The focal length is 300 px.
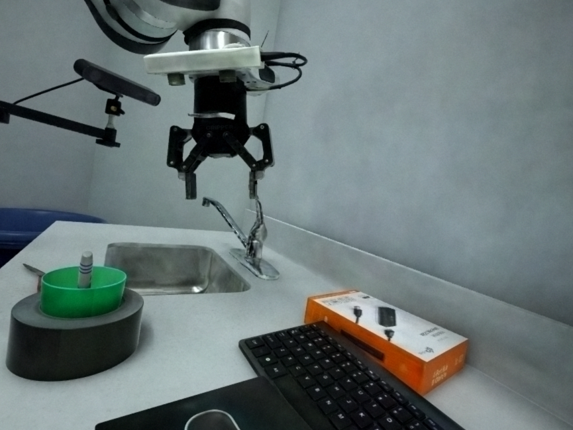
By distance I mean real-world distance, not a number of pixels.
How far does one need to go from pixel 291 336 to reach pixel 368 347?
0.333ft

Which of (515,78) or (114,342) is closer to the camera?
(114,342)

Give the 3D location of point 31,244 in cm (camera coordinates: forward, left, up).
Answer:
(68.1, 56.7, -6.3)

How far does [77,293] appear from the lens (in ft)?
0.986

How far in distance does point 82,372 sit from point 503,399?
0.463 metres

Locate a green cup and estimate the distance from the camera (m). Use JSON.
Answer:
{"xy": [59, 284], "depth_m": 0.345}

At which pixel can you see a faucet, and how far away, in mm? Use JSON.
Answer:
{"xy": [253, 247], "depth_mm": 769}

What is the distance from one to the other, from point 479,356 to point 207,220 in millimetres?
1091

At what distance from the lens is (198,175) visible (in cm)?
131.6

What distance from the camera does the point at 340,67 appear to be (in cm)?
79.1

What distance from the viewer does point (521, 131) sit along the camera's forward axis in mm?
410

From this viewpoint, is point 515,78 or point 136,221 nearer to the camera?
point 515,78

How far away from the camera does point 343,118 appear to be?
2.492 feet

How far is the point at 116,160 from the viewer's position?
4.713 ft

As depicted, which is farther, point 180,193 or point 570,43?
point 180,193

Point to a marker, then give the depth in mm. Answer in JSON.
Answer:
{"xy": [87, 283], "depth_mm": 302}

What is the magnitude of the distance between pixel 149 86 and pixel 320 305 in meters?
1.350

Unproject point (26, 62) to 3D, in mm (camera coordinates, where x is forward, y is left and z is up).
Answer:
(1301, 1135, 667)

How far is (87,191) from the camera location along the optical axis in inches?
58.36

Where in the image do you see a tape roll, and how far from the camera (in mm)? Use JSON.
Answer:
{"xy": [75, 346], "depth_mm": 290}

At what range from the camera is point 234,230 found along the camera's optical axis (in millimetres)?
809
